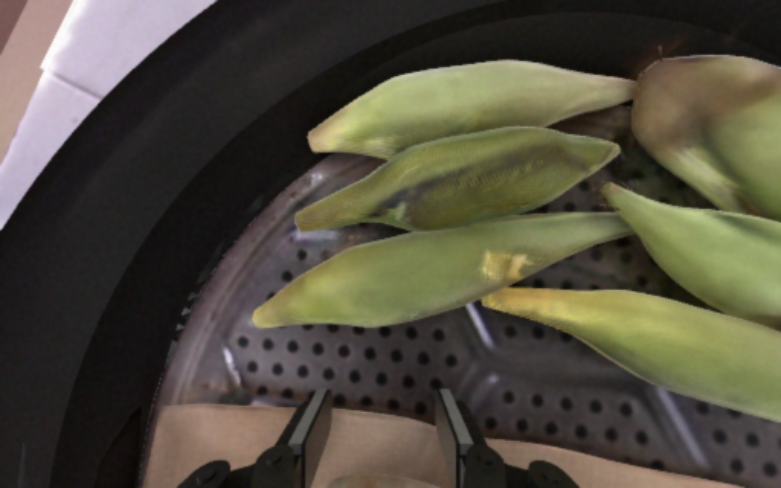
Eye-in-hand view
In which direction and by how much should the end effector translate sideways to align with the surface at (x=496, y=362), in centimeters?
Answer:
right 6.8 centimeters
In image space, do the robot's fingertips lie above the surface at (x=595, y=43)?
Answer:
no
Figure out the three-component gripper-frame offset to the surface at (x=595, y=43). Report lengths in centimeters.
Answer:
right 12.1 centimeters, up 20.1 centimeters, forward 0.8 centimeters
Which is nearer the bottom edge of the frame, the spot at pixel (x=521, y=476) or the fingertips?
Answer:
the spot at pixel (x=521, y=476)
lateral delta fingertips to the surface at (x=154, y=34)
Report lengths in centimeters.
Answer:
left 15.1 centimeters
